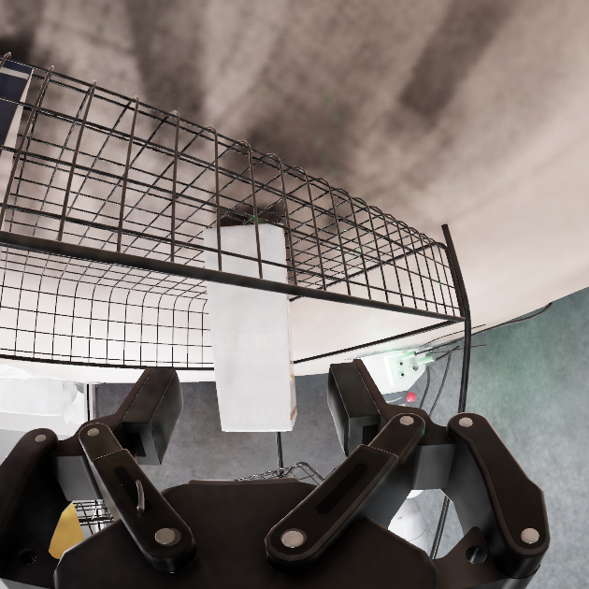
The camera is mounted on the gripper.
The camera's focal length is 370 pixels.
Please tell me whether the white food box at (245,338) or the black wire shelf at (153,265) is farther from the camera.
the white food box

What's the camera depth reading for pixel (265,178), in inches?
about 6.1 inches

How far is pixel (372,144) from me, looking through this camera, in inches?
about 5.4 inches

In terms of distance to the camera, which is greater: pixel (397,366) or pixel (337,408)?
pixel (397,366)

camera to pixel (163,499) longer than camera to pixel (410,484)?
no

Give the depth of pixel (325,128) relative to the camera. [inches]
about 5.0 inches

